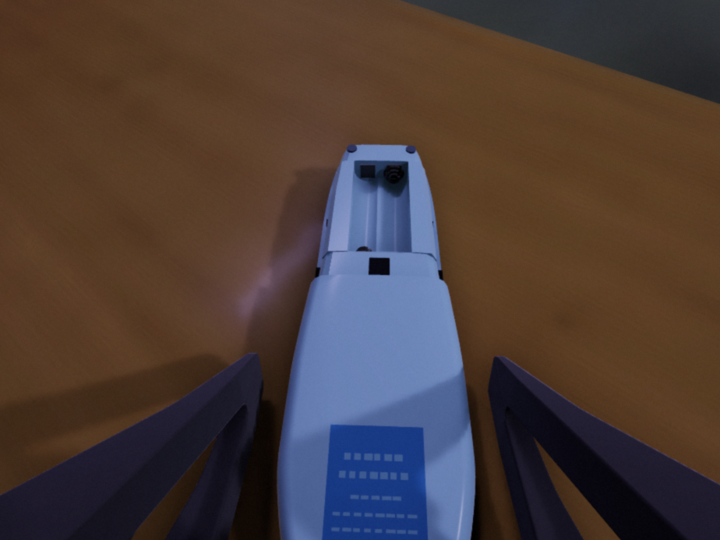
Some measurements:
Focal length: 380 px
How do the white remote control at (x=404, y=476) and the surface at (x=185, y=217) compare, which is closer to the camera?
white remote control at (x=404, y=476)
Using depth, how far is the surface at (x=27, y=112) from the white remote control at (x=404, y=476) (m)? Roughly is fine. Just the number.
0.26
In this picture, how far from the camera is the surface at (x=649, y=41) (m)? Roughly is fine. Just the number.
1.11
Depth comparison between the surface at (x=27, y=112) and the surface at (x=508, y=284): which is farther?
surface at (x=27, y=112)
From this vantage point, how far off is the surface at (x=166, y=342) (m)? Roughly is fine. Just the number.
0.14
